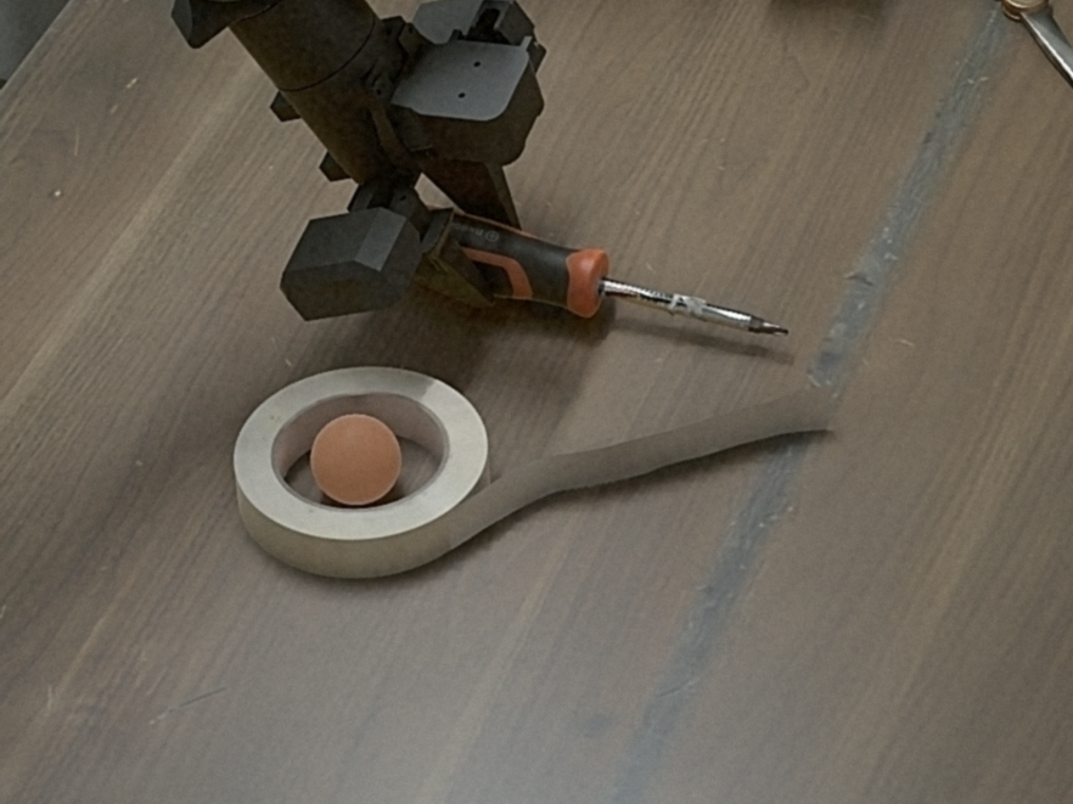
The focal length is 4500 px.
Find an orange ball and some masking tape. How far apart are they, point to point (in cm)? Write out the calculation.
Orange ball: at (348, 450), depth ≈ 202.4 cm
Masking tape: at (260, 499), depth ≈ 202.0 cm
Difference in the image plane ≈ 4.5 cm
Depth difference = 202.4 - 202.0 = 0.4 cm
Distance = √(difference in the image plane² + depth difference²) = √(4.5² + 0.4²) = 4.5 cm
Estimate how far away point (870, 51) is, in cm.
229.4
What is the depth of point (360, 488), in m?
2.027
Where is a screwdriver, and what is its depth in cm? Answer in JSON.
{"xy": [576, 274], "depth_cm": 212.3}
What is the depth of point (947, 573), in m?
2.006
